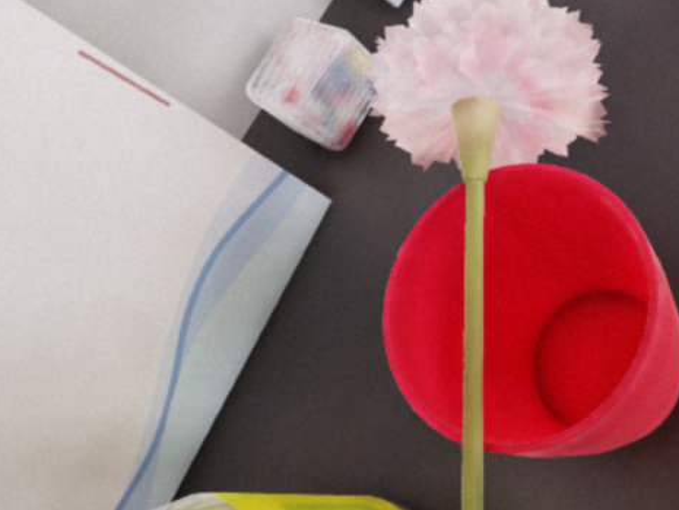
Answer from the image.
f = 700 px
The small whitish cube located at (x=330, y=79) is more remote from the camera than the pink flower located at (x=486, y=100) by 13.4 cm.
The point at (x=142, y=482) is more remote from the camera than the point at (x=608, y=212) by 14.1 cm.
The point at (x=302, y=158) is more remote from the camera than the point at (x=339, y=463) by 6.7 cm.
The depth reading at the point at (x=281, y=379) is 31.9 cm.
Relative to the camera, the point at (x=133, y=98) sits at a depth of 26.1 cm.
